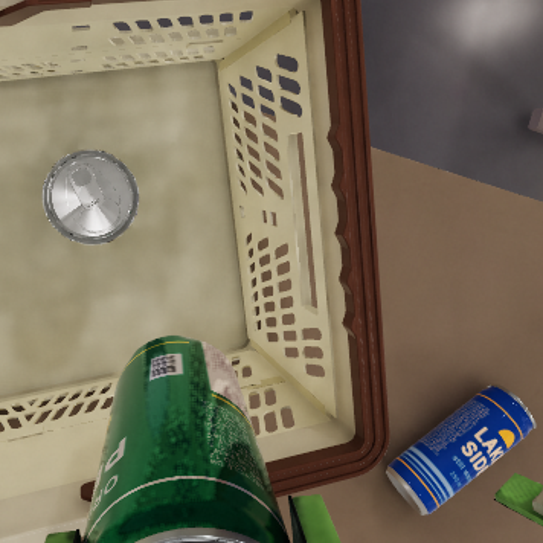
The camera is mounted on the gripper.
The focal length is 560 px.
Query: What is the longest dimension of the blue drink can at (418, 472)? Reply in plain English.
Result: About 14.1 cm.
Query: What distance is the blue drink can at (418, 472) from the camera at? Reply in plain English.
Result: I'd say 50.4 cm.
